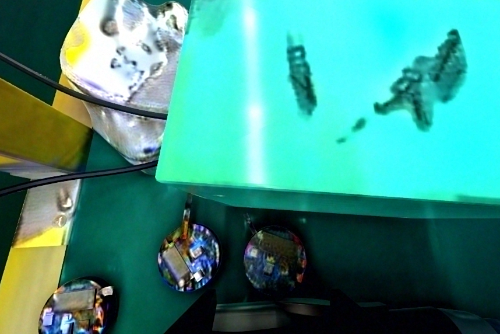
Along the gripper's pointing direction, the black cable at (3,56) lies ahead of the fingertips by 7 cm.
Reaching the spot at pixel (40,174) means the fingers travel 18 cm to the left, 5 cm up and 6 cm forward.
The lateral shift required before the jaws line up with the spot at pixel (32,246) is 18 cm to the left.
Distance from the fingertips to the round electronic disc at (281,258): 4 cm.
